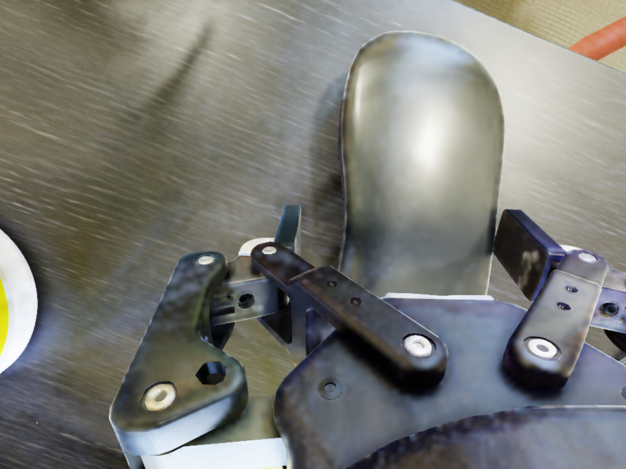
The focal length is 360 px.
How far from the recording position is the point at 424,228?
0.498 feet

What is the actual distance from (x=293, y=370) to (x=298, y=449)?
17 mm

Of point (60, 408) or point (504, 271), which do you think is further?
point (60, 408)

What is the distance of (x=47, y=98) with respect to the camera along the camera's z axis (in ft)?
0.649

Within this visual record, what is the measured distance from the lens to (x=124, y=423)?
0.063 m

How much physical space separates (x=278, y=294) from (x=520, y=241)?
95mm

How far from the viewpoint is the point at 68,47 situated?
0.194 meters

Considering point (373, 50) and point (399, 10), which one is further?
point (399, 10)

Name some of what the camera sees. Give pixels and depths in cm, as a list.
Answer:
- glasses case [425, 83]: 14.5 cm

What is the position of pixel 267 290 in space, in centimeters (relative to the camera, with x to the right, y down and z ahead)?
(-1.4, 1.8, 11.3)

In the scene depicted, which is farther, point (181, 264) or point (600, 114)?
point (600, 114)

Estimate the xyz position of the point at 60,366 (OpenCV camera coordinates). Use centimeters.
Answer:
(-14.8, 7.8, 21.9)

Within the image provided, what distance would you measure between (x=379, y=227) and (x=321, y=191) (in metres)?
0.056

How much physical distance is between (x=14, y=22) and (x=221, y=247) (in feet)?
0.514

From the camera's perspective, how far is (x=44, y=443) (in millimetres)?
226

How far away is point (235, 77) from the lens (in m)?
0.192

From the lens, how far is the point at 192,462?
7.0 centimetres

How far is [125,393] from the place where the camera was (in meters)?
0.068
